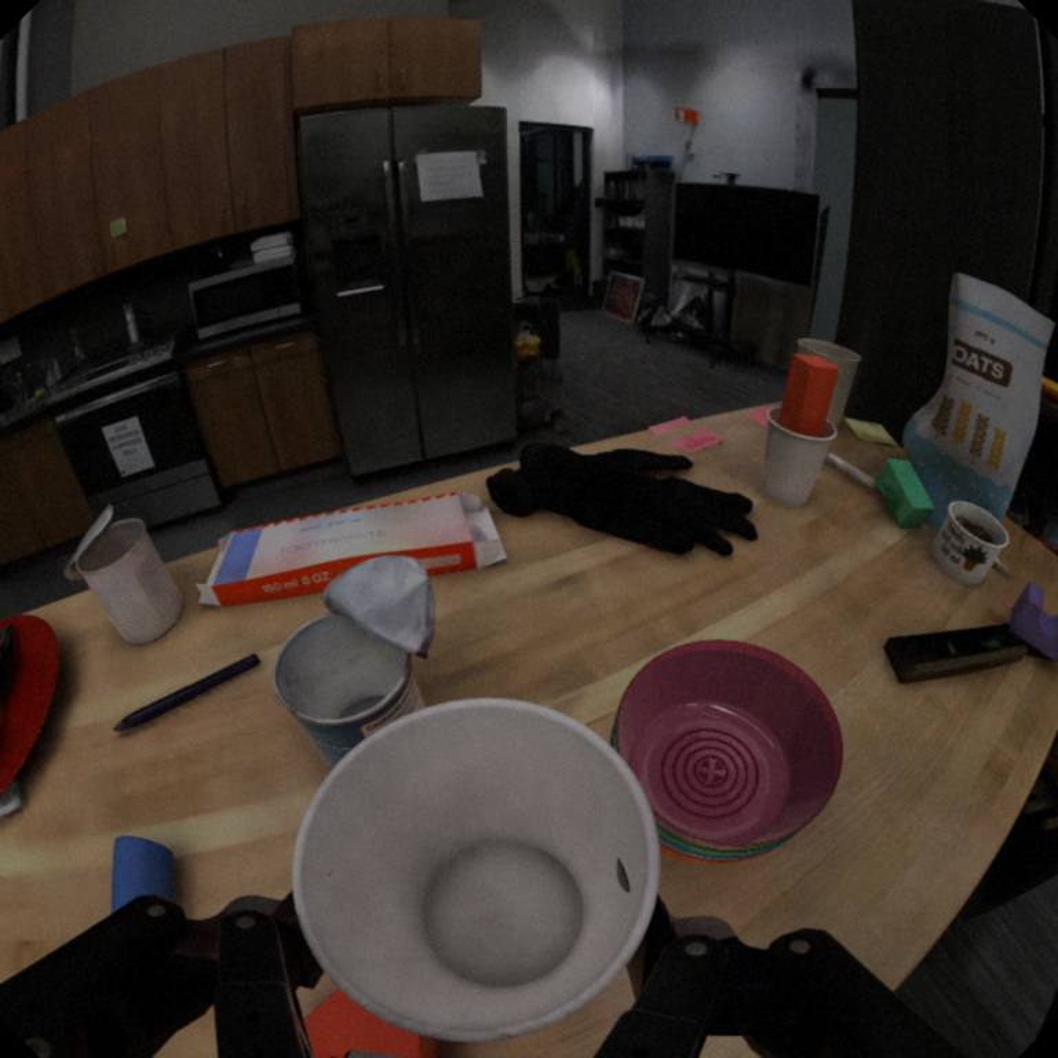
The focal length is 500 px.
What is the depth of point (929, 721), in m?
0.267
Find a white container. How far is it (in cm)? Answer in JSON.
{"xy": [962, 554], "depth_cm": 36.8}
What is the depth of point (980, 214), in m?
0.482
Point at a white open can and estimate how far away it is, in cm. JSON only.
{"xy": [142, 590], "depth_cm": 32.8}
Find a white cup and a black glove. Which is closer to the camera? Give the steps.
White cup: at (418, 896), depth ~ 13.4 cm
Black glove: at (604, 503), depth ~ 47.2 cm
Compare the depths: 13.4 < 47.2
Closer: white cup
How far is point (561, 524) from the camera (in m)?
0.474
